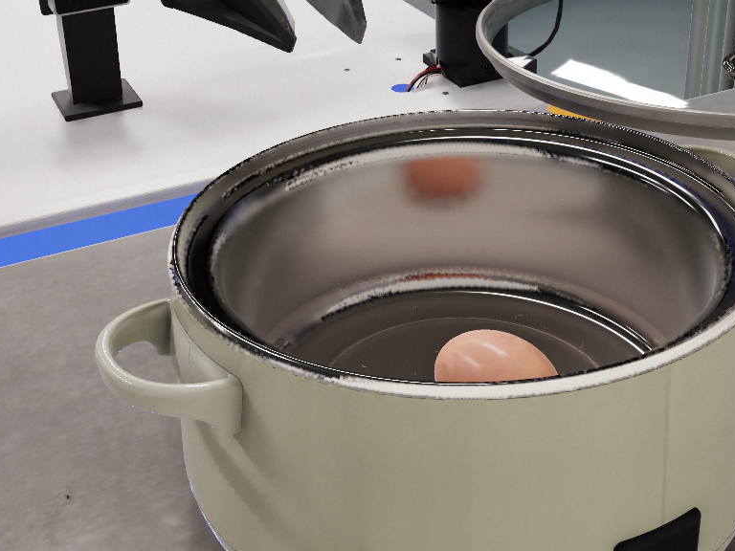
How far from the camera would you say the surface at (571, 175) is, in centimeters? Digits only.
=> 53.7
How far apart, point to point, are the surface at (416, 509) and the surface at (495, 488), in centimeters? Digits only.
=> 2.8
What's the spatial distance between the surface at (323, 306) and the surface at (50, 262), in centimeters? Digits only.
=> 25.2
